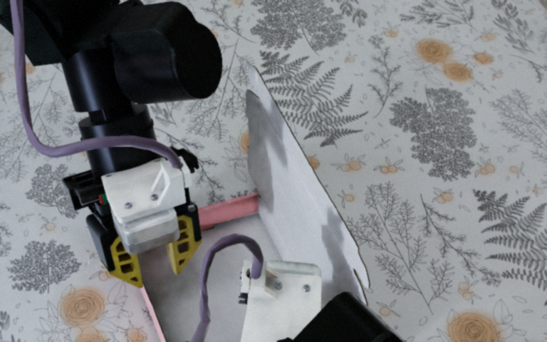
<question>Along the viewing direction, how far away is the spot at pixel <482, 219>?</question>
<answer>0.952m</answer>
<question>What's the distance from my viewpoint to the spot at pixel <470, 25>?</question>
<answer>1.144m</answer>
<question>Looking from the camera, how much further away is the spot at pixel <327, 146> than the spot at pixel <273, 307>?</question>
<answer>0.315m</answer>
<question>i need the depth for the spot at pixel <419, 164></question>
<answer>0.998m</answer>
<question>depth from camera for the spot at pixel <187, 117></question>
<answer>1.037m</answer>
<question>Estimate how far from the lens the spot at pixel <187, 134> is.</question>
<answer>1.022m</answer>
<question>Tell me the distance between the spot at pixel <470, 25> and the spot at pixel <273, 307>.</question>
<answer>0.563m</answer>
